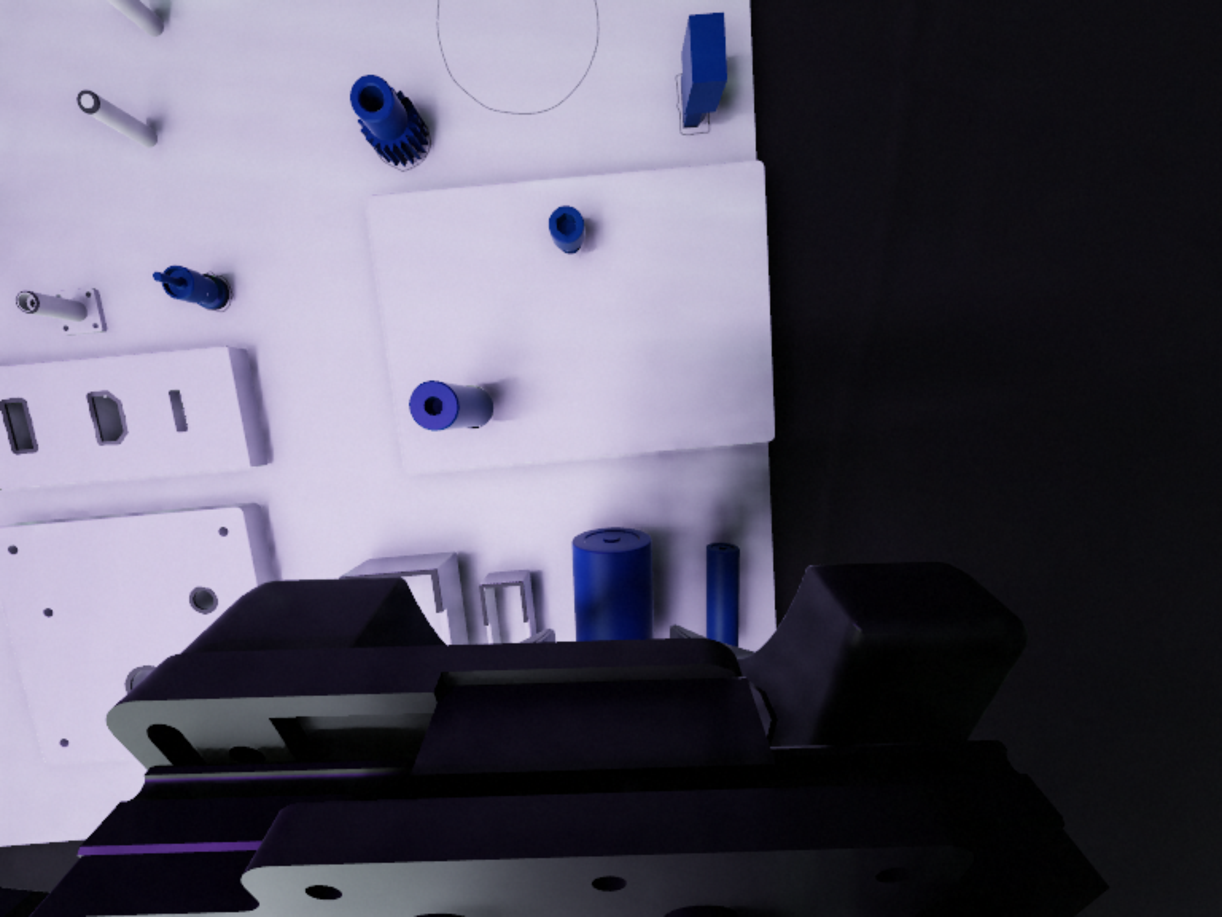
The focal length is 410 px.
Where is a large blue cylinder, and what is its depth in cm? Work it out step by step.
Position in the image: (608, 594)
Endpoints: (572, 585), (652, 582)
Apparent size = √((652 - 572)² + (585 - 582)²) = 80 px
Physical size ≈ 3.1 cm
Distance = focal length · physical size / apparent size = 410 · 3.1 / 80 = 15.9 cm
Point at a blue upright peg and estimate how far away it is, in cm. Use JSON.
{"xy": [439, 401], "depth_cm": 13.1}
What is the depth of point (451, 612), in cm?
17.2
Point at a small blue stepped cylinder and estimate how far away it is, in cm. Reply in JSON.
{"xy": [196, 285], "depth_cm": 15.6}
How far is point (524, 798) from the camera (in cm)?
3.0
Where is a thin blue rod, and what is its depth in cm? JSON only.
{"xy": [716, 553], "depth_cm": 17.0}
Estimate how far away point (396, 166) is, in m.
0.164
